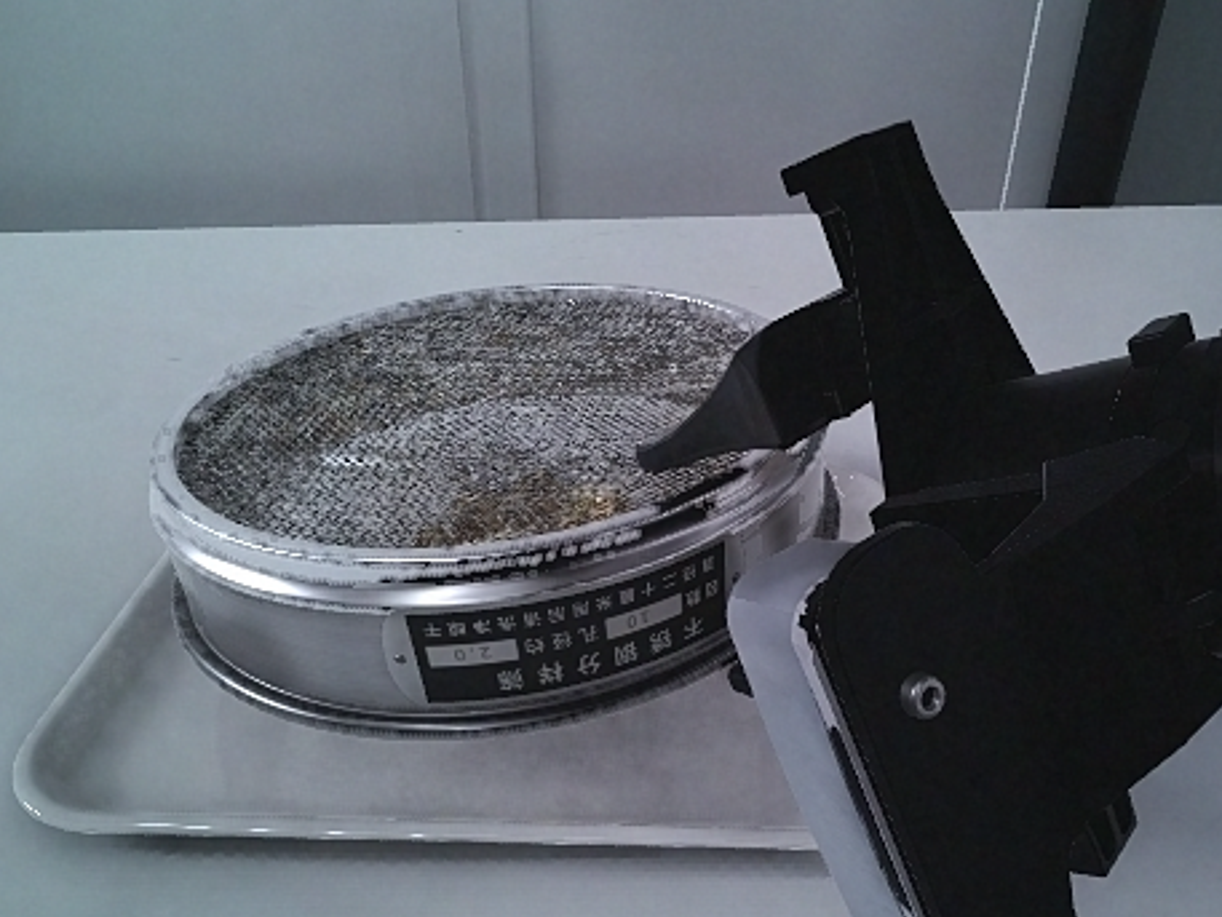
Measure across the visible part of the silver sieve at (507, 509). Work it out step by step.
Actual size ≈ 16.7 cm
Edge pixels: (173, 566), (823, 457)
Apparent size = sqrt((823 - 173)^2 + (566 - 457)^2) = 659 px
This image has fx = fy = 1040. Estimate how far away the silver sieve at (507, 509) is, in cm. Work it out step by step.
Distance = focal length * actual size / apparent size = 1040 * 16.7 / 659 = 26.4 cm
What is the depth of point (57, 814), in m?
0.26
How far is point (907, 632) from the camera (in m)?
0.13
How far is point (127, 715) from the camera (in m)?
0.30
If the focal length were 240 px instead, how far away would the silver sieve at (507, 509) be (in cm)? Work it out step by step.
Distance = focal length * actual size / apparent size = 240 * 16.7 / 659 = 6.1 cm
